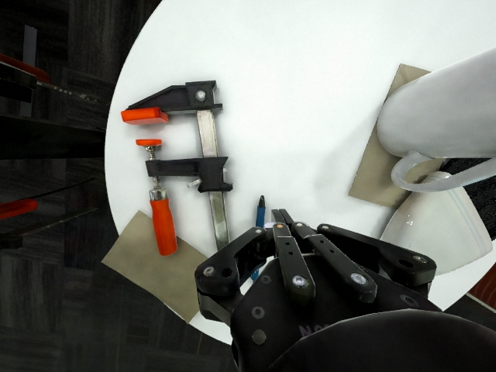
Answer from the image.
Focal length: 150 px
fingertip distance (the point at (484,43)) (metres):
0.313
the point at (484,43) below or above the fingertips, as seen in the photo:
above
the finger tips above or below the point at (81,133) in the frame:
below
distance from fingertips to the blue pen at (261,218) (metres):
0.039
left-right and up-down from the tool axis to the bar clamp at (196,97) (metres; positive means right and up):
(-0.089, 0.129)
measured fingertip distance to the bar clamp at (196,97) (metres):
0.159
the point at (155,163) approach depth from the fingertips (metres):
0.029
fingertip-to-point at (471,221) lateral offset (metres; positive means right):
0.249
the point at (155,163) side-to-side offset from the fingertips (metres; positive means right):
-0.143
